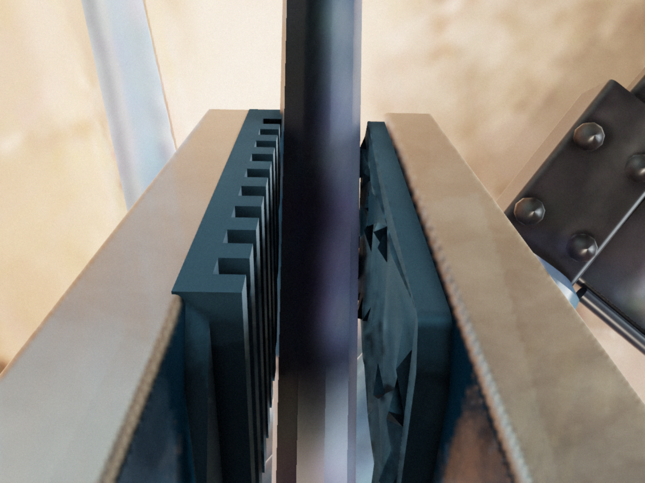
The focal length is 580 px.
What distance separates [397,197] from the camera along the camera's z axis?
0.157ft

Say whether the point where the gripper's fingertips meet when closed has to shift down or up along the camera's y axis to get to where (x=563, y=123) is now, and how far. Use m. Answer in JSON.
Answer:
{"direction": "up", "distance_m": 0.038}

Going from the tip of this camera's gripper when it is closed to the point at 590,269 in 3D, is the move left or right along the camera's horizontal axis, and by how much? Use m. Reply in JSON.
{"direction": "right", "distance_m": 0.092}

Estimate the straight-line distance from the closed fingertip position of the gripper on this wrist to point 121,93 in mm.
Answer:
213

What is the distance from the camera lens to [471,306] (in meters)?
0.032

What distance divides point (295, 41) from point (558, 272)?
151 mm

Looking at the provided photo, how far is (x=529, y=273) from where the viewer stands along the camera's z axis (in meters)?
0.036

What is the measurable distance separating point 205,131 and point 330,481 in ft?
0.128

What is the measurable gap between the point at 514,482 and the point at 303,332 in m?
0.040

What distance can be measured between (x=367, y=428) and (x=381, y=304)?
0.442 ft

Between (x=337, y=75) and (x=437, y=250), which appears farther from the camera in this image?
(x=337, y=75)

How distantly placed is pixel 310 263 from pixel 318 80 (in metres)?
0.020

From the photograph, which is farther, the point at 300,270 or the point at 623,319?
the point at 623,319

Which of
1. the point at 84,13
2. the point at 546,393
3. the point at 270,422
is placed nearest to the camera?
the point at 546,393

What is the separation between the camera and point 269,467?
17.5 centimetres

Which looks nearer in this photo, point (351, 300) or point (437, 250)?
point (437, 250)

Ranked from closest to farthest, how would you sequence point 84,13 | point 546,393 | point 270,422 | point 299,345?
point 546,393
point 299,345
point 270,422
point 84,13

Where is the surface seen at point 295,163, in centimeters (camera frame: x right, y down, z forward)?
(-0.3, -0.9, 6.3)

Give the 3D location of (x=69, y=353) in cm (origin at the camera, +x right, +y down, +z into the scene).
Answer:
(-1.2, 0.5, 2.8)

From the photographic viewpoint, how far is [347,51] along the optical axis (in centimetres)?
6.4

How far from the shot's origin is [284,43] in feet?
0.215

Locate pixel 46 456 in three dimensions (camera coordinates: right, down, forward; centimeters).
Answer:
(-1.1, 0.8, 2.2)

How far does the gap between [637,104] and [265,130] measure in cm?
17.4

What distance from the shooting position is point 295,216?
0.204 feet

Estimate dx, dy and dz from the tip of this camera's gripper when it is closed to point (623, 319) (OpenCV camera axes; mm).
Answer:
(102, 31, 120)

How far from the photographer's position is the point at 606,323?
195 millimetres

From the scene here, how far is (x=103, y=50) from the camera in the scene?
25.8cm
